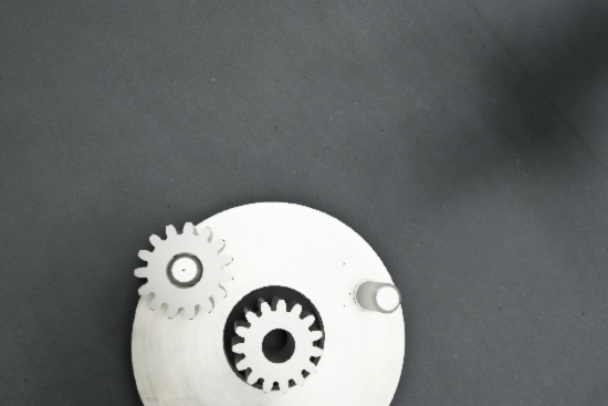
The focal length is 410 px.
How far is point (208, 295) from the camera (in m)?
0.17
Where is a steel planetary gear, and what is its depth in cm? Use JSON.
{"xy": [293, 324], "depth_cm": 18.8}
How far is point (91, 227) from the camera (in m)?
0.20
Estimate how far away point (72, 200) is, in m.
0.20
